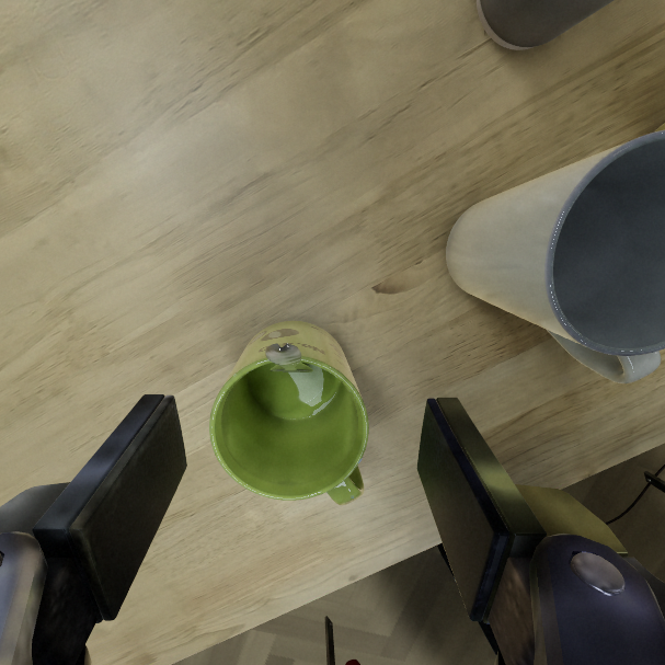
- Can you tell how far the spoon seen at 289,354 is from the camera? Report lengths in centimetres.
- around 12.1 centimetres
- Can you tell how far the green cup seen at 313,436 is from the camera? Report lengths in centimetres.
- around 26.1 centimetres
- Can you tell how far the surface at 604,374 is from the camera? Report lengths in centimetres.
- around 21.2 centimetres
- Can you tell how far the surface at 538,217 is from the camera? Report lengths in centimetres.
- around 15.9 centimetres
